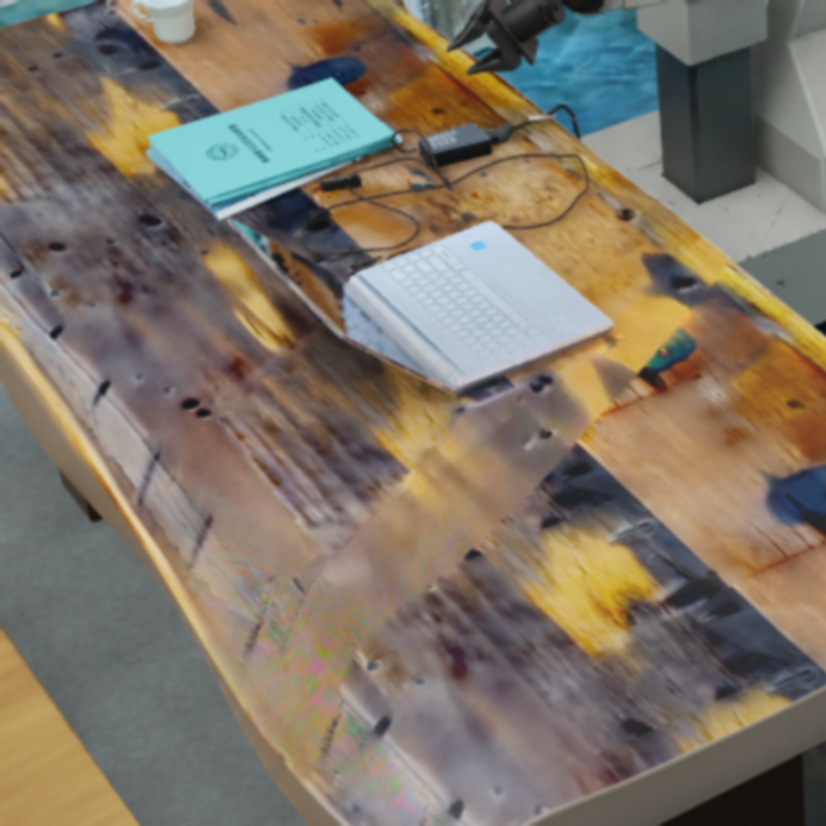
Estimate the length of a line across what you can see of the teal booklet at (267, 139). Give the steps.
Actual size ≈ 29.4 cm
Endpoints: (174, 170), (364, 107)
Size in the image = √((364 − 174)² + (170 − 107)²) = 200 px
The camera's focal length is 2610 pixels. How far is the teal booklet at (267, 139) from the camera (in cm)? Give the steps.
Distance from the camera = focal length × actual size ÷ size in the image = 2610 × 29.4 ÷ 200 = 383.7 cm
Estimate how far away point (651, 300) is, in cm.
337.3
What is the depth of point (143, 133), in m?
3.806
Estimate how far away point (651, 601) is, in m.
2.900
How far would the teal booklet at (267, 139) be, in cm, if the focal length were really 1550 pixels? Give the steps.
Distance from the camera = focal length × actual size ÷ size in the image = 1550 × 29.4 ÷ 200 = 227.8 cm
